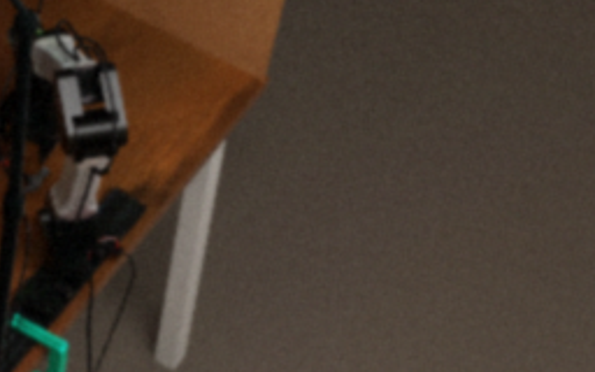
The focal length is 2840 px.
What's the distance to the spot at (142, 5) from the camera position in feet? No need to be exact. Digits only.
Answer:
16
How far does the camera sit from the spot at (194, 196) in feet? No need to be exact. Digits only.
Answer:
16
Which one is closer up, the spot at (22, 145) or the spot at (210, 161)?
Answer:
spot at (22, 145)
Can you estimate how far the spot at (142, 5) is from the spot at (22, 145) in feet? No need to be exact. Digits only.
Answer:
3
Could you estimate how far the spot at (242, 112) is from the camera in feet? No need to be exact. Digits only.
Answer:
16
